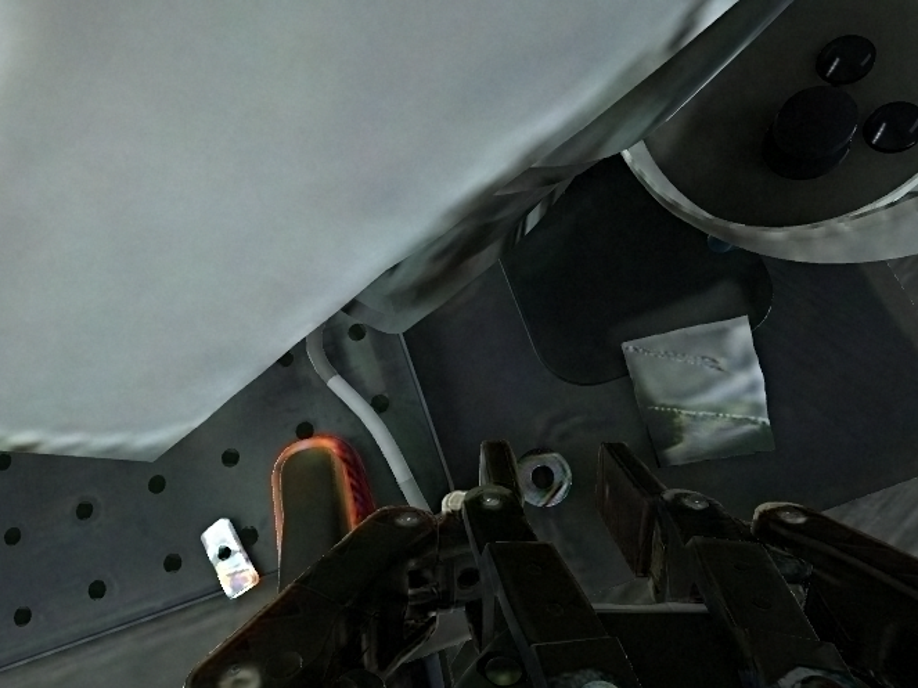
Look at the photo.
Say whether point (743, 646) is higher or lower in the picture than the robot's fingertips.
Point (743, 646) is lower in the picture.
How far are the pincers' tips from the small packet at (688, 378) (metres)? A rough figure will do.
0.06 m.
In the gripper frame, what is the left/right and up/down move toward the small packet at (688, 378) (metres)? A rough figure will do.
To center the small packet at (688, 378) on the tool axis, the gripper moves 0.05 m to the right and 0.02 m up.
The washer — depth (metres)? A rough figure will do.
It's roughly 0.18 m from the lens.
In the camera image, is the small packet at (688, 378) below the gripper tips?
No.
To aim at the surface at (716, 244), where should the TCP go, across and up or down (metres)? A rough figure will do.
Roughly 0.06 m to the right and 0.06 m up.
